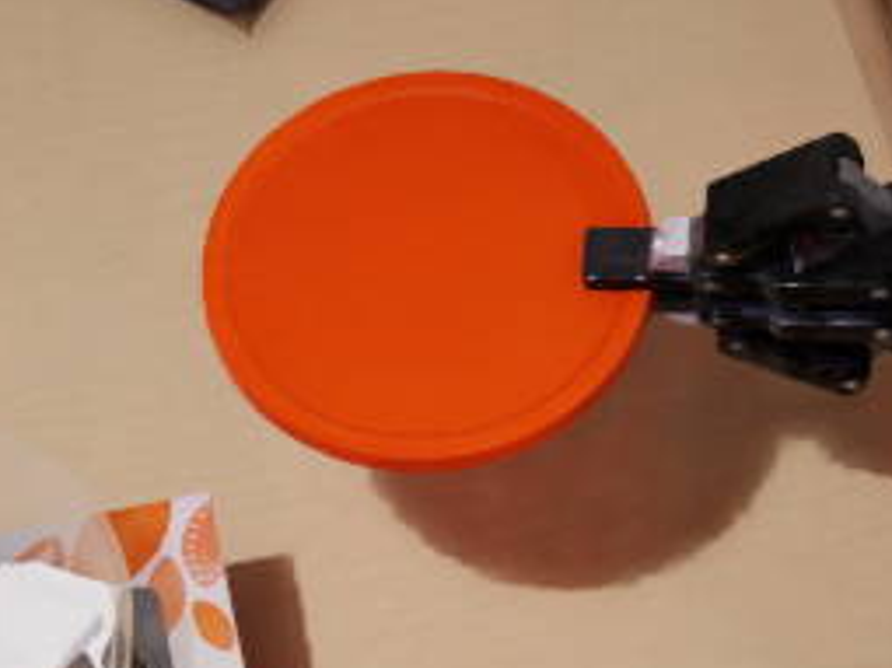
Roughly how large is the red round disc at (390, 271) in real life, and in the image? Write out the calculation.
True size ≈ 13.1 cm
Edge pixels: (202, 271), (579, 271)
Size in the image = 579 − 202 = 377 px
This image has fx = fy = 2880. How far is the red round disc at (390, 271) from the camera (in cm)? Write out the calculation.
Depth = focal length × true size / size in the image = 2880 × 13.1 / 377 = 100.1 cm
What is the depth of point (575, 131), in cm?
101.4
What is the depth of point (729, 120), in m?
1.288
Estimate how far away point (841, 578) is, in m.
1.191
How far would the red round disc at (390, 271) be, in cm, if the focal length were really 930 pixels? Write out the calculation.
Depth = focal length × true size / size in the image = 930 × 13.1 / 377 = 32.3 cm
